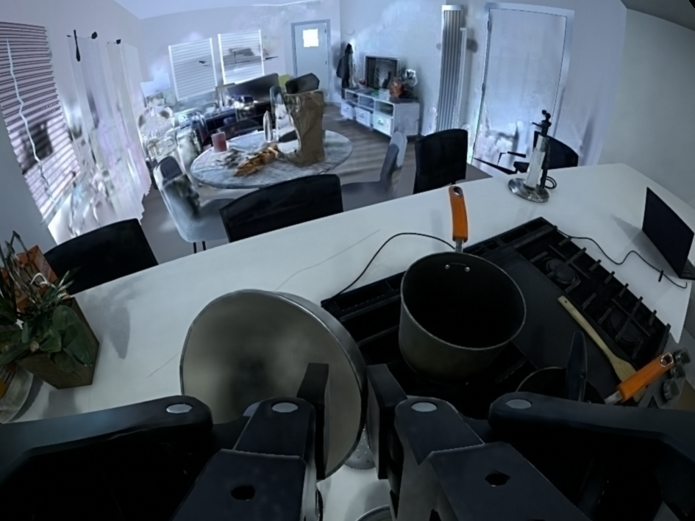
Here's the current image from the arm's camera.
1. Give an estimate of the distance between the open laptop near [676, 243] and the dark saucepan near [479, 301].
97.3 centimeters
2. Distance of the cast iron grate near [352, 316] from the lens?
54.0 centimeters
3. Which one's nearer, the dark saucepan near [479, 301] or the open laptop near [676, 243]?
the dark saucepan
